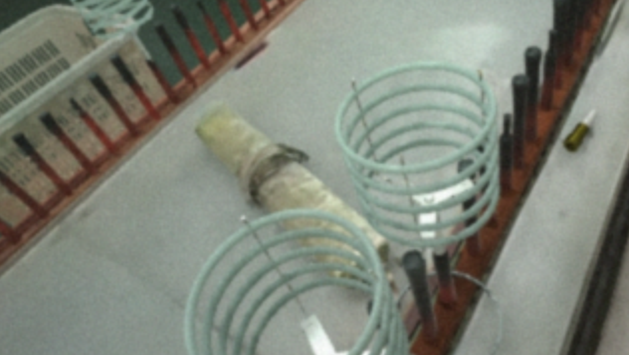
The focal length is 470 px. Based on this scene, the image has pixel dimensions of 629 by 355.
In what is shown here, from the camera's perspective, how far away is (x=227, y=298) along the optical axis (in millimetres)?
608

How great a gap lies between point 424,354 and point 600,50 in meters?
0.576

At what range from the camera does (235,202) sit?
720 millimetres

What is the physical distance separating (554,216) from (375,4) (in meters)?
0.641

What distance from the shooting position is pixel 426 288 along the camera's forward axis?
1.313ft

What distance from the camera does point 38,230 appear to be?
0.806 meters

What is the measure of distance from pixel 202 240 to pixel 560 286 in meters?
0.470

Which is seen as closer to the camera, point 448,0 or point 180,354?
point 180,354

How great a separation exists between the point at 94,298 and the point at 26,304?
116 mm

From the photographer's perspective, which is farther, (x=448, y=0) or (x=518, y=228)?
(x=448, y=0)

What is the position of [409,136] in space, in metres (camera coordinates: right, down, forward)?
(0.145, -0.063, 0.704)

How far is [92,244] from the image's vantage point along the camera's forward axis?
754 mm

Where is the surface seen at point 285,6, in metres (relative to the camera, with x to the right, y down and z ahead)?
(-0.068, -0.411, 1.109)

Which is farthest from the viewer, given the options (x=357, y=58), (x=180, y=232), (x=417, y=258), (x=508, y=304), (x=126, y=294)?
(x=357, y=58)

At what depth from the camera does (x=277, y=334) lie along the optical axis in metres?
0.553

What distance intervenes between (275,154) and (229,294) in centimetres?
19.8

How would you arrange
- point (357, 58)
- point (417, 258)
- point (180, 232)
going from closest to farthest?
1. point (417, 258)
2. point (180, 232)
3. point (357, 58)

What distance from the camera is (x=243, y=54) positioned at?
1.015 meters

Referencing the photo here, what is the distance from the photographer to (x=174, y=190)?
2.569 ft

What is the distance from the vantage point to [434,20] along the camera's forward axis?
0.896 meters

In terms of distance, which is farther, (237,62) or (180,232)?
(237,62)

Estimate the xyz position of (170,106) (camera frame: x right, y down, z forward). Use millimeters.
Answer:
(-290, -144, 950)

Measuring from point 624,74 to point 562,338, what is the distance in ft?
1.429
